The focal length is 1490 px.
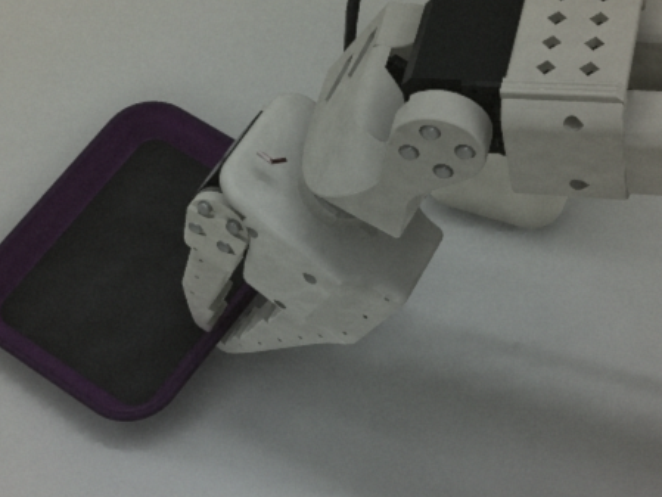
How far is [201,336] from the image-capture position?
1.660 feet

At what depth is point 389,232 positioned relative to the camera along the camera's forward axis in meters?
0.393

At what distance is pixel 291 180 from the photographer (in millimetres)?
422

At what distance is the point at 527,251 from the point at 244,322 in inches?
4.83

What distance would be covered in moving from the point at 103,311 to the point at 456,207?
14.0cm

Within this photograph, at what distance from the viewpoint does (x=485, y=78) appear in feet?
1.163

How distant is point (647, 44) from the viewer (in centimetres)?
36.4

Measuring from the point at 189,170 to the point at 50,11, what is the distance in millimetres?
115

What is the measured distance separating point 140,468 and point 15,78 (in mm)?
178

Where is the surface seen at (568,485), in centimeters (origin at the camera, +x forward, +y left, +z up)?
(50.2, -8.0, -8.0)

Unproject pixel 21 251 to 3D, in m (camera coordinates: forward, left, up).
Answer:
(0.519, 0.108, -0.001)

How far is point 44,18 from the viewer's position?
603 millimetres

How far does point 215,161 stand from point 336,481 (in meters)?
0.124

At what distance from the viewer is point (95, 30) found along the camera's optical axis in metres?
0.602

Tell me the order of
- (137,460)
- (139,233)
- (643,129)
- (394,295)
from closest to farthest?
(643,129)
(394,295)
(137,460)
(139,233)

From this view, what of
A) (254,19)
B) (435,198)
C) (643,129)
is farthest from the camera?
(254,19)

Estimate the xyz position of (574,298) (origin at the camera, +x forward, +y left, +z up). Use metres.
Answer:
(0.546, -0.088, -0.018)

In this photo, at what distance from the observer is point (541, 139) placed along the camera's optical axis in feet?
1.144

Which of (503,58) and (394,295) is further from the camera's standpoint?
(394,295)

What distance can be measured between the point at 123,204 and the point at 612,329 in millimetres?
182

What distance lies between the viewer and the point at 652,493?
1.650ft

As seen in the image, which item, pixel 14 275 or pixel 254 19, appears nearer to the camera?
pixel 14 275
